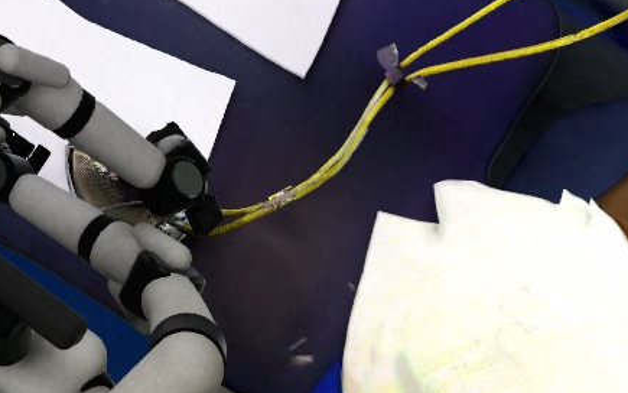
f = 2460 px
From the viewpoint of this photo, point [377, 15] is 350 cm away.
From the viewpoint of this photo, point [495, 20] is 351 cm away.
From the viewpoint of this photo, point [64, 172] is 335 cm away.
From the viewpoint of this photo, point [51, 337] is 257 cm away.
From the viewpoint of this photo, point [399, 94] is 345 cm away.
From the viewpoint of this photo, point [223, 366] is 269 cm away.
From where the picture was taken, point [126, 379] is about 269 cm away.
